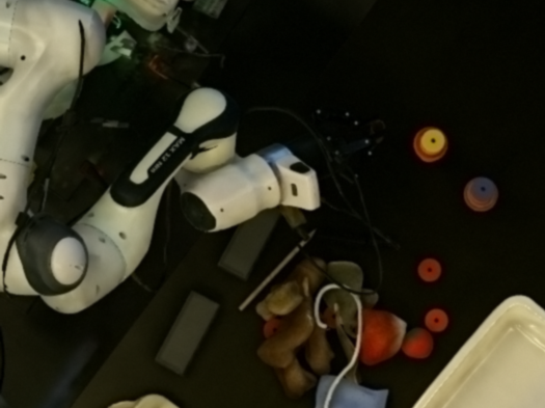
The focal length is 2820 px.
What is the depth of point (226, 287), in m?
4.487
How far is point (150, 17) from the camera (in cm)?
424.5
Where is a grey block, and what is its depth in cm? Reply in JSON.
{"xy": [194, 319], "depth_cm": 444.9}
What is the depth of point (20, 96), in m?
3.978
